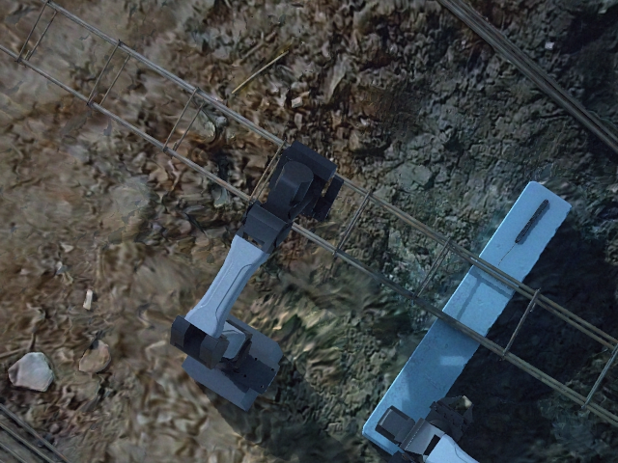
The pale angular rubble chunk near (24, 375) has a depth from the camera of 4.67m.
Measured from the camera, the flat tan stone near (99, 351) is 4.67m away.
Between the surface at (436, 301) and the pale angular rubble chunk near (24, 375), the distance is 0.87m.
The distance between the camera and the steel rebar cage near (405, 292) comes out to 4.35m.
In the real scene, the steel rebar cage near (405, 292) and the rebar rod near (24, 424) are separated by 0.86m, point to point.
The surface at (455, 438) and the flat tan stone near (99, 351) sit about 0.85m from each other.
